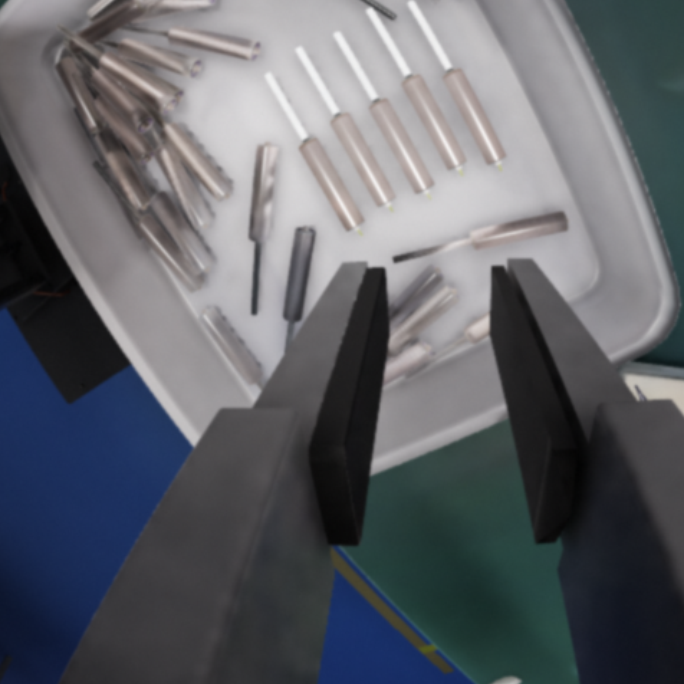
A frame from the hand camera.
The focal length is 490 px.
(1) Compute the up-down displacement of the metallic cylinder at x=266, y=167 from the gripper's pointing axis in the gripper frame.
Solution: up 3 mm
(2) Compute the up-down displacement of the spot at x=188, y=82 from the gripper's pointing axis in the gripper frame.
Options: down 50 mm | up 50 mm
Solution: up 50 mm
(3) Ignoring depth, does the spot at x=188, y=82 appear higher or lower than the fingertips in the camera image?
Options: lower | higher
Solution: higher
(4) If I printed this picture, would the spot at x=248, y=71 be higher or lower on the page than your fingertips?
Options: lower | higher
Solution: higher
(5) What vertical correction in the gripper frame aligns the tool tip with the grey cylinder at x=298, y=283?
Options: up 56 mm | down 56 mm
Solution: down 56 mm
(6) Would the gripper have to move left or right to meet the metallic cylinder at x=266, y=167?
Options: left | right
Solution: left
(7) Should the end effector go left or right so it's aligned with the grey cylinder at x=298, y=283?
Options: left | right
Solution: left
